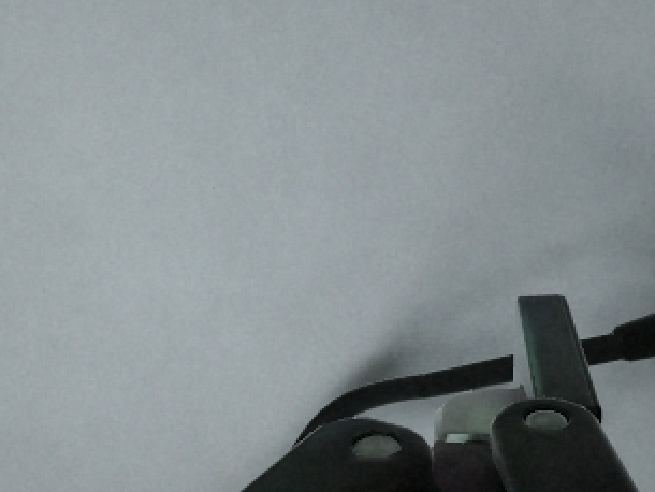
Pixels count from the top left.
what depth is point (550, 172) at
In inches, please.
10
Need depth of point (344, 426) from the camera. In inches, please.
5
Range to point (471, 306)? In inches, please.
10
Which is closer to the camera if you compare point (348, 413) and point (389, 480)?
point (389, 480)
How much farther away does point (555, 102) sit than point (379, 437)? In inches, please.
5
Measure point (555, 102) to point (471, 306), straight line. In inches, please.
2
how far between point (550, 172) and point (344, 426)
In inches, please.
5
